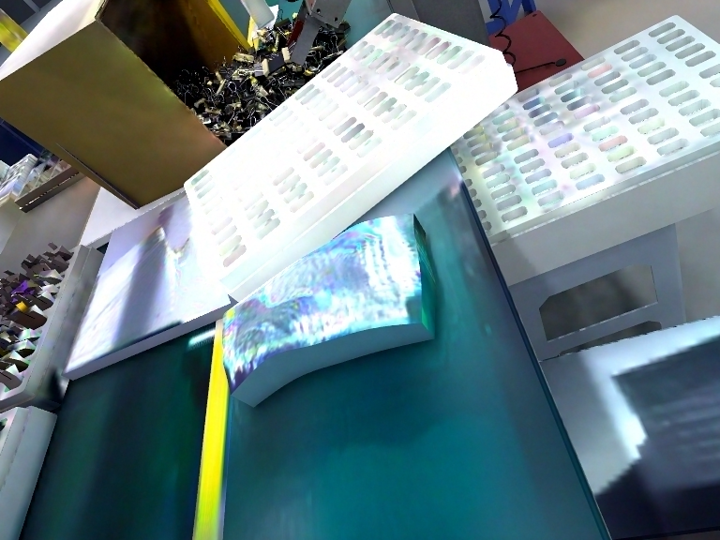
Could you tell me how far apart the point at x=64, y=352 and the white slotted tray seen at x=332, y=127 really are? Looks like 579 mm.
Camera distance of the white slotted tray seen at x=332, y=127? The white slotted tray seen at x=332, y=127 sits about 717 mm away.
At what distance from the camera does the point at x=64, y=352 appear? Roughly 775 mm.
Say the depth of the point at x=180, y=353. 677 mm.
